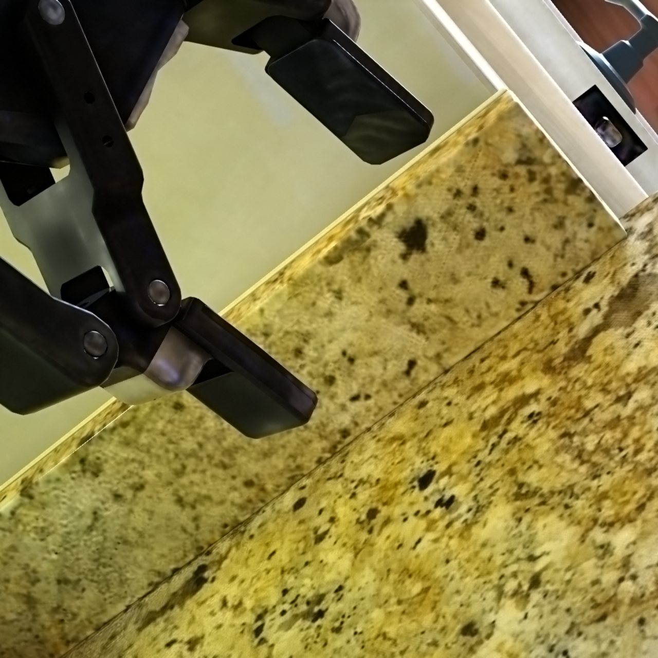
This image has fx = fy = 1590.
- d_depth(the spot at column 366, row 462, the spot at column 542, row 535): 148 millimetres.
- the spot at column 535, row 587 distance from viewpoint: 692 millimetres.
- nearer to lens (the spot at column 55, row 21 / the spot at column 278, row 631): The spot at column 55, row 21.
- depth to the spot at column 606, row 121: 954 millimetres.
